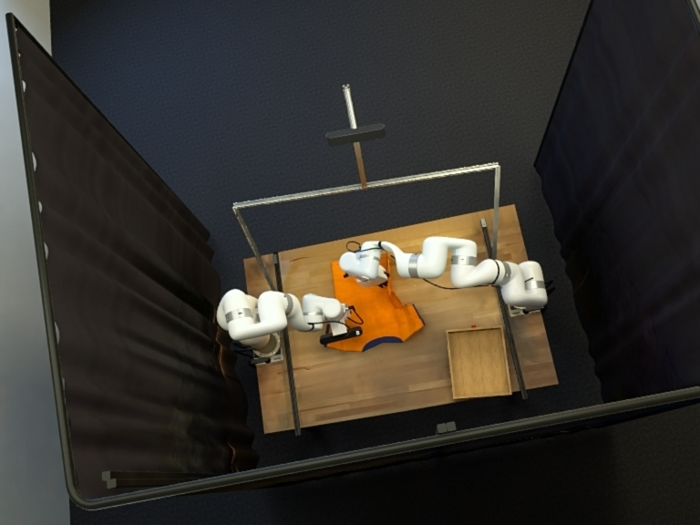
**Question:** At what distance from the camera does the surface at (401, 517) appear? A rough figure will do. Don't use digits.
**Answer:** Three hundred thirty-four centimetres

**Question:** Determine whether the surface at (265, 185) is located at a distance greater than 300 centimetres from the camera. Return a boolean.
**Answer:** True

**Question:** is the box at (480, 372) closer than 200 centimetres to the camera
Return a boolean.
**Answer:** False

**Question:** Camera distance of the surface at (240, 183)? A rough figure will do. Don't use digits.
**Answer:** Three hundred ninety-eight centimetres

**Question:** I'm wondering how far the box at (480, 372) is from the surface at (620, 522). A rough figure will do. Don't use digits.
**Answer:** One hundred twenty-two centimetres

**Question:** How much greater is the camera distance to the surface at (620, 522) than to the surface at (639, 242)? A rough figure will do. Don't use digits.
**Answer:** Seventy-three centimetres

**Question:** Could you estimate how far the surface at (561, 454) is from the camera? A rough figure will do. Don't use digits.
**Answer:** Three hundred thirty-four centimetres

**Question:** Let me know the depth of the surface at (328, 388). A rough figure will do. Don't use digits.
**Answer:** Two hundred seventy-seven centimetres

